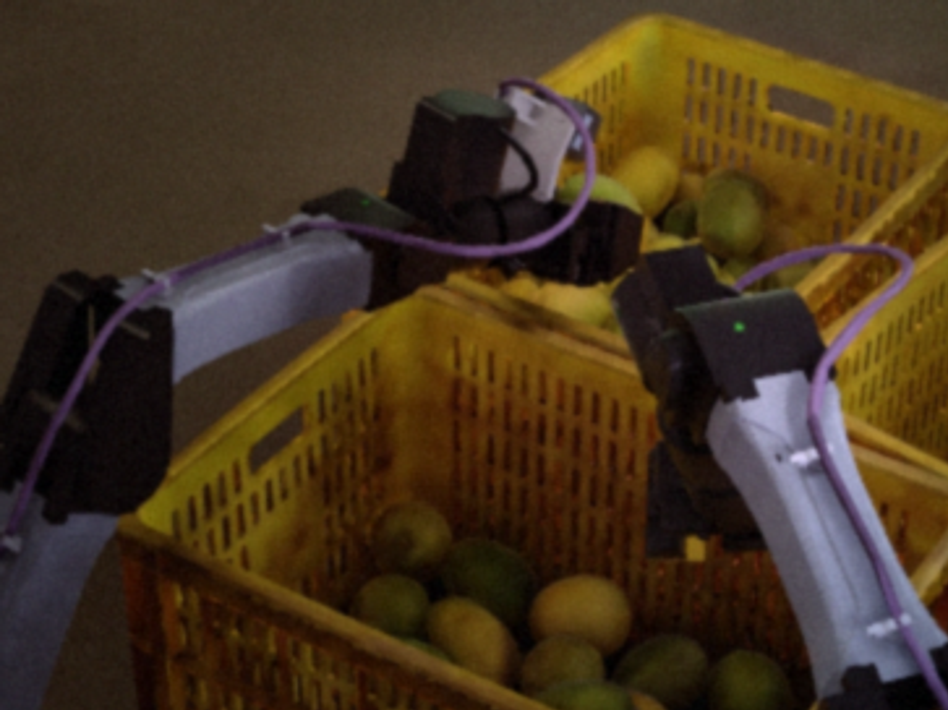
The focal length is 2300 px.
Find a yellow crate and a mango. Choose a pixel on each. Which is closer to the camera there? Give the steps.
Yellow crate: pixel (620, 87), depth ≈ 213.0 cm
Mango: pixel (758, 687), depth ≈ 169.1 cm
Compare the depths: 169.1 < 213.0
Closer: mango
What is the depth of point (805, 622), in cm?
114.9
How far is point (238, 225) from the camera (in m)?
2.269
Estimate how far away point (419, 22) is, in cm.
263.5
